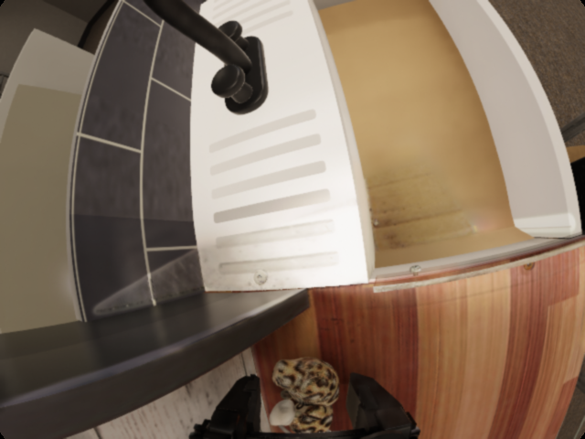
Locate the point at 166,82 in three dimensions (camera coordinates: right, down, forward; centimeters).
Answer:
(-10.1, -11.0, 16.2)

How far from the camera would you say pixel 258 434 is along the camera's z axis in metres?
0.08

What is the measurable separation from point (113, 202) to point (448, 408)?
238mm

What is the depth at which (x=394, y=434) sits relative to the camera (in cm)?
6.3

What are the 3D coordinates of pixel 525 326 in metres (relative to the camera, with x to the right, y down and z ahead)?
(0.137, 0.063, 0.091)

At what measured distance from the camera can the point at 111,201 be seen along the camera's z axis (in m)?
0.11

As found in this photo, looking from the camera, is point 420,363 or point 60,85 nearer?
point 420,363

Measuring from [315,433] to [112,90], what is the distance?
216 mm

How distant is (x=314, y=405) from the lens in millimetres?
113

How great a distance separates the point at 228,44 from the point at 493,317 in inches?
9.00

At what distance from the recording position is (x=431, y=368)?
112mm

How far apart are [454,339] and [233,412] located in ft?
0.40

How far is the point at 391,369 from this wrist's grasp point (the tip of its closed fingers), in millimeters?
53

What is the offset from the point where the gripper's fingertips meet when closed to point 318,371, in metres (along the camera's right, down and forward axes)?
(0.008, -0.014, 0.003)

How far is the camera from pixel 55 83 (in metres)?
0.42

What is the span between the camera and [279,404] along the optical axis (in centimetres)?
12.2

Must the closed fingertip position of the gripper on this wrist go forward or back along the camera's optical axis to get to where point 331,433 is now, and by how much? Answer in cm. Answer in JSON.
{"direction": "back", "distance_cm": 3.9}

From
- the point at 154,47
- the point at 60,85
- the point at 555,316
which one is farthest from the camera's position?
the point at 60,85

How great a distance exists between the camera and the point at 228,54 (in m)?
0.13

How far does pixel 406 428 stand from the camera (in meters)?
0.07

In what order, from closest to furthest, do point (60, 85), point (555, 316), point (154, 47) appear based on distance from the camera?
1. point (555, 316)
2. point (154, 47)
3. point (60, 85)

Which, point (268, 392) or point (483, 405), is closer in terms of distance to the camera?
point (483, 405)

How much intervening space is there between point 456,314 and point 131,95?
0.24 m

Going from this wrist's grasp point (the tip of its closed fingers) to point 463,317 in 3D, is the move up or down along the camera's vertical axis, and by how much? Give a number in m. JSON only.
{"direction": "up", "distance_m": 0.043}

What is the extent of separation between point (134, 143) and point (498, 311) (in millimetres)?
242

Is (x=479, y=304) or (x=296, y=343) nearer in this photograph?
(x=479, y=304)

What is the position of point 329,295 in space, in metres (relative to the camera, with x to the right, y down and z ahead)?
(0.021, 0.044, 0.138)
